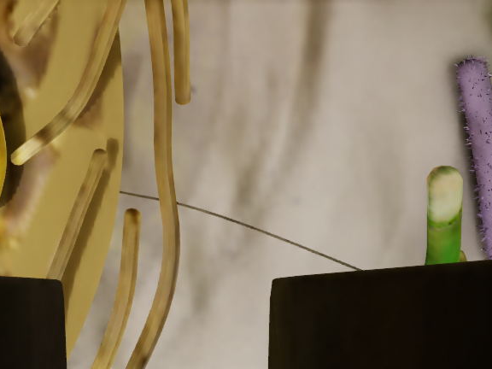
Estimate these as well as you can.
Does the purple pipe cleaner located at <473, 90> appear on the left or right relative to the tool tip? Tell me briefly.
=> Should be right.
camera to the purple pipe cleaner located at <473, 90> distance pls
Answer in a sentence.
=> The depth is 18.8 centimetres.
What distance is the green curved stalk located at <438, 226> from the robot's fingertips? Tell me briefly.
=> Roughly 10.7 centimetres.
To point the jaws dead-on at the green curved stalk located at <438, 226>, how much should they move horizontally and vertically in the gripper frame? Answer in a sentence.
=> The in-plane displacement from the gripper axis to the green curved stalk located at <438, 226> amounts to 5.7 centimetres to the right and 1.4 centimetres down.
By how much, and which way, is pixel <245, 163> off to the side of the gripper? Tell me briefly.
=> 1.7 centimetres to the right to line up with pixel <245, 163>.
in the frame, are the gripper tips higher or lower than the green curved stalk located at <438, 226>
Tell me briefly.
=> In the frame, the gripper tips appear lower than the green curved stalk located at <438, 226>.
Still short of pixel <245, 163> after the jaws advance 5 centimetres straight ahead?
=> yep
